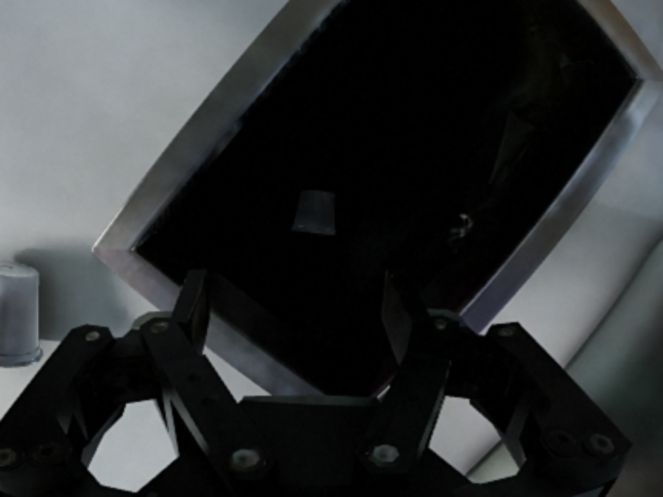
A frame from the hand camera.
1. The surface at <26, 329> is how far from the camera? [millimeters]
198 millimeters
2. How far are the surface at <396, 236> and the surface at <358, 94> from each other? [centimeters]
16.8 centimeters
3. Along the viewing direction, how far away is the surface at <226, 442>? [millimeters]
85 millimeters
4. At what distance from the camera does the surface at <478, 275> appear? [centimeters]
25.5 centimeters
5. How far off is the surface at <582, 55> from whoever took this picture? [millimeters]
252 millimeters
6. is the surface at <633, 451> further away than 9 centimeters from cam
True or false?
True
